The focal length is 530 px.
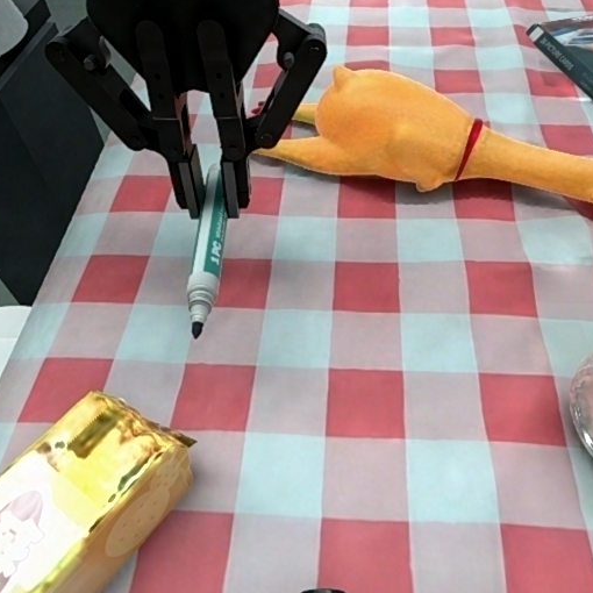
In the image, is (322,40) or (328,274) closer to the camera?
(322,40)

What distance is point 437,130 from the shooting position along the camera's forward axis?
34.6 centimetres

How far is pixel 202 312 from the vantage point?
25.7 cm

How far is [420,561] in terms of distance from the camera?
22.8cm

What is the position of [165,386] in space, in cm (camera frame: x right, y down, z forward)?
(-7.1, 4.9, 29.3)

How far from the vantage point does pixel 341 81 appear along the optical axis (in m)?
0.36

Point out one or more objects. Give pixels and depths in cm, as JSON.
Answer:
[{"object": "orange rubber chicken", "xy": [436, 130], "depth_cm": 34.6}, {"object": "gold biscuit package", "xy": [93, 518], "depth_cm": 20.4}]

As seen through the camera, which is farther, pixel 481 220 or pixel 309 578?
pixel 481 220

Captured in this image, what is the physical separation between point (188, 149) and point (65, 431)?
0.15 metres

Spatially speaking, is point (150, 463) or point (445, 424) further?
point (445, 424)

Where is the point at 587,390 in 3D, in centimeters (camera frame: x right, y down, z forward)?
(14.0, 4.5, 24.9)

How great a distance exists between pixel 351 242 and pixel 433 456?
15.4 cm

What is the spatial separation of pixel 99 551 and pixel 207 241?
15.2 cm

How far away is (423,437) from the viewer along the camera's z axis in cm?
26.5

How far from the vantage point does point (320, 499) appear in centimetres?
24.9

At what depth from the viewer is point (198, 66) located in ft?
0.83

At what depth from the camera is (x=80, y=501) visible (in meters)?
0.21

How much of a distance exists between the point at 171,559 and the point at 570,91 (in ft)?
1.54
